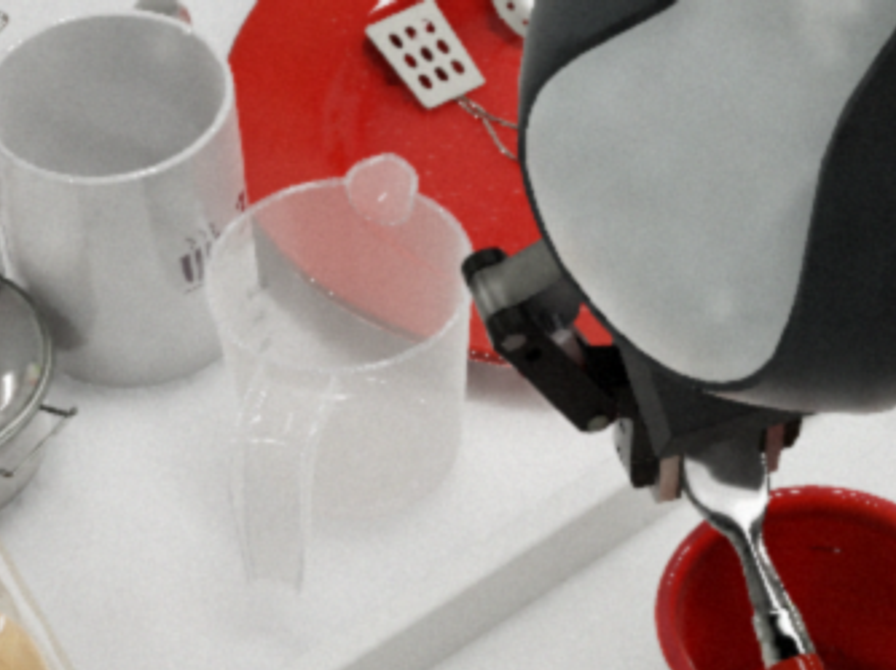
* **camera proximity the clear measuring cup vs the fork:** fork
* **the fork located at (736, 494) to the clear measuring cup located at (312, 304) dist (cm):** 25.4
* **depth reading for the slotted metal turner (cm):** 122.8
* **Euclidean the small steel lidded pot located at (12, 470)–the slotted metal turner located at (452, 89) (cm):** 23.1
